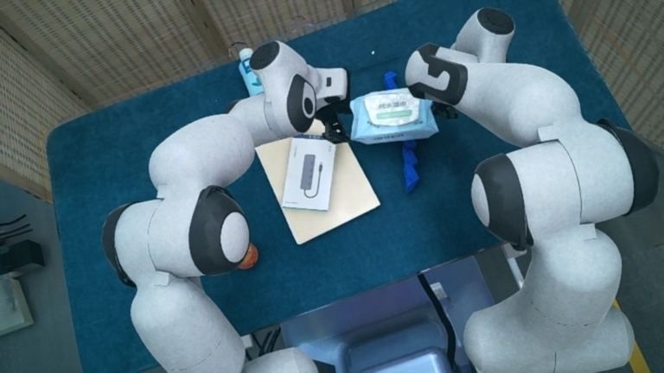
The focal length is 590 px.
* **camera range to the blue snake puzzle at (407, 154):** 4.6 ft
* **depth at the wet wipes pack at (382, 125):** 4.4 ft
* **farther from lens, the spot at (86, 177) or the spot at (118, 268):** the spot at (86, 177)
